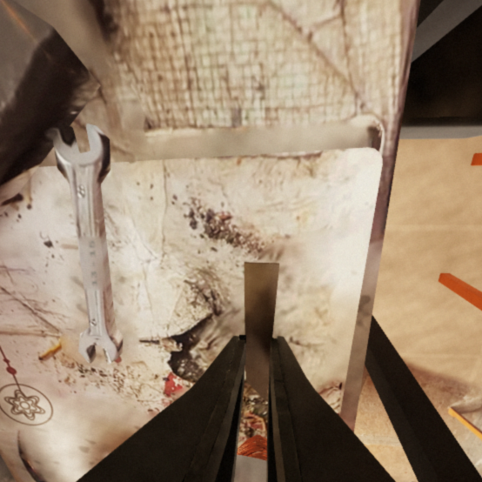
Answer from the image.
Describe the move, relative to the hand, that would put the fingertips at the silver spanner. Left by 2.9 inches, up by 1.1 inches, forward by 1.0 inches.
